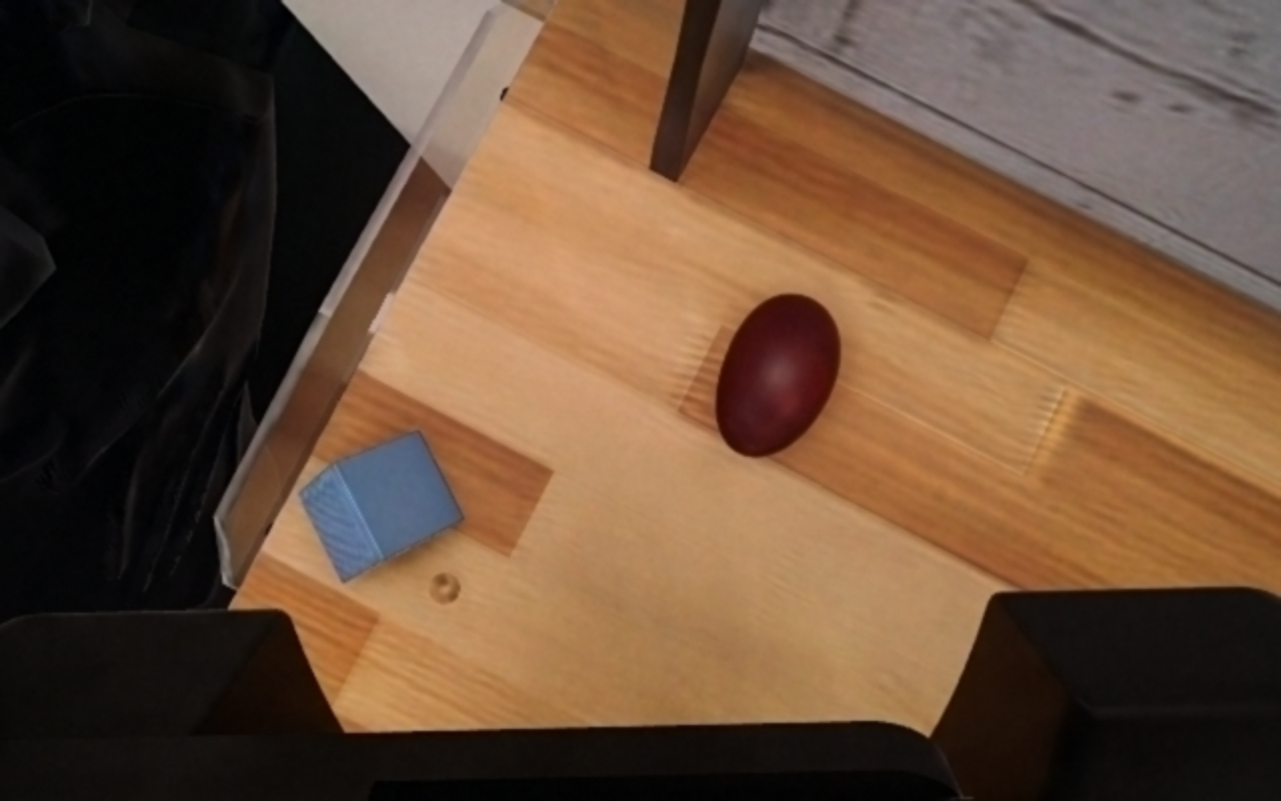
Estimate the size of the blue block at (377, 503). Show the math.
Real size ~ 3.9 cm
Endpoints: (316, 534), (440, 472)
Apparent size = sqrt((440 - 316)**2 + (534 - 472)**2) = 139 px
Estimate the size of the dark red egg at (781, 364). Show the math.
Real size ~ 4.9 cm
Endpoints: (745, 456), (809, 296)
Apparent size = sqrt((809 - 745)**2 + (456 - 296)**2) = 172 px
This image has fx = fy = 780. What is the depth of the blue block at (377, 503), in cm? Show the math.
Depth = focal length * real size / apparent size = 780 * 3.9 / 139 = 21.9 cm
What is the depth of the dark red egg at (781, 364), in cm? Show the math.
Depth = focal length * real size / apparent size = 780 * 4.9 / 172 = 22.2 cm
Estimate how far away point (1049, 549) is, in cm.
22.7
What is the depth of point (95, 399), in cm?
27.0
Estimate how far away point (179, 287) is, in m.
0.30
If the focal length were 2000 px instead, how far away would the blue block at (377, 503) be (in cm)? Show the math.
Depth = focal length * real size / apparent size = 2000 * 3.9 / 139 = 56.1 cm
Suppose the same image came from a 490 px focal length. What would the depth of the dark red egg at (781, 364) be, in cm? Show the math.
Depth = focal length * real size / apparent size = 490 * 4.9 / 172 = 14.0 cm
